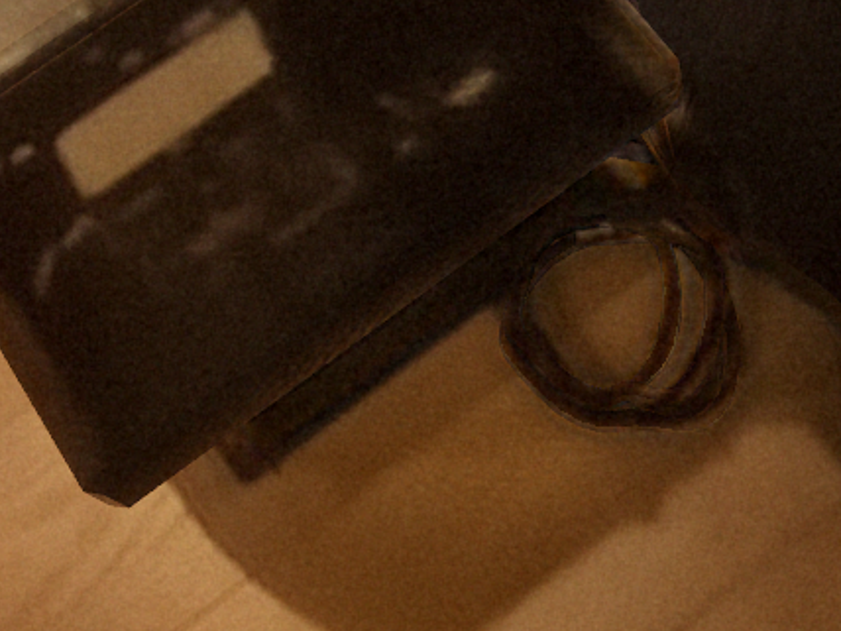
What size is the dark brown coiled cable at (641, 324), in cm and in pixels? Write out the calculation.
Physical size ≈ 8.7 cm
Edges: (501, 320), (740, 327)
Size in the image = √((740 − 501)² + (327 − 320)²) = 239 px
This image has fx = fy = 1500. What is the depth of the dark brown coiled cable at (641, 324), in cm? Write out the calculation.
Distance = focal length × physical size / size in the image = 1500 × 8.7 / 239 = 54.6 cm
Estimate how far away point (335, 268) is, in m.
0.300
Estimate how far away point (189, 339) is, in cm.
29.9
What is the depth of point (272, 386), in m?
0.302
